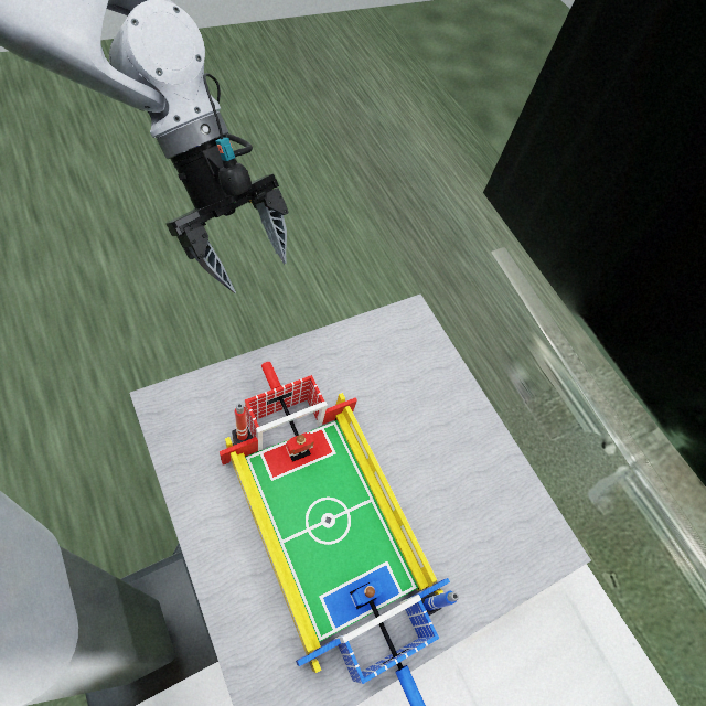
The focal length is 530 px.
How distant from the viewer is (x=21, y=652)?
330 millimetres

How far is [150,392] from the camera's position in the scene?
711 mm

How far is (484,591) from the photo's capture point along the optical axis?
648 mm

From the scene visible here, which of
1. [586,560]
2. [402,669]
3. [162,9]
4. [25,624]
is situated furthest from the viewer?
[586,560]

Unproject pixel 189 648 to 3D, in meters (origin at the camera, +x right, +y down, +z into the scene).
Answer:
(-0.330, 0.595, 1.071)

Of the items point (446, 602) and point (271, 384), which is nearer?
point (446, 602)

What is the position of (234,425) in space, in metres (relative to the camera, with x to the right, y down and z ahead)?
(-0.158, 0.096, 0.705)

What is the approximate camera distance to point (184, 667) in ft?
3.46

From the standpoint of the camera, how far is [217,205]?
0.59 metres

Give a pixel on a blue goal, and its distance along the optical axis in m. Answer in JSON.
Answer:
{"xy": [415, 613], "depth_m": 0.593}

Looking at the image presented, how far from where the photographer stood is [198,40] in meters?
0.54

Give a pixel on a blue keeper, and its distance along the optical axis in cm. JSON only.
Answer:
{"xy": [362, 599], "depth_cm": 57.8}

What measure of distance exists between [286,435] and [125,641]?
1.042 ft

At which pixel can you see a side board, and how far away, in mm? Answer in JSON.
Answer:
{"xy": [302, 614], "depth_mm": 589}

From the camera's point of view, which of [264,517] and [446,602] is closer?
[446,602]

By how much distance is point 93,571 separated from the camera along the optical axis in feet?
2.05

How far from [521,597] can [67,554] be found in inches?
20.46

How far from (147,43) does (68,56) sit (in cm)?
7.2

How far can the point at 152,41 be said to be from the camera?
1.676 feet

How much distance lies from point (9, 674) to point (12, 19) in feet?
1.65

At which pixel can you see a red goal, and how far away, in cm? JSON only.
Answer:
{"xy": [264, 404], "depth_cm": 68.2}
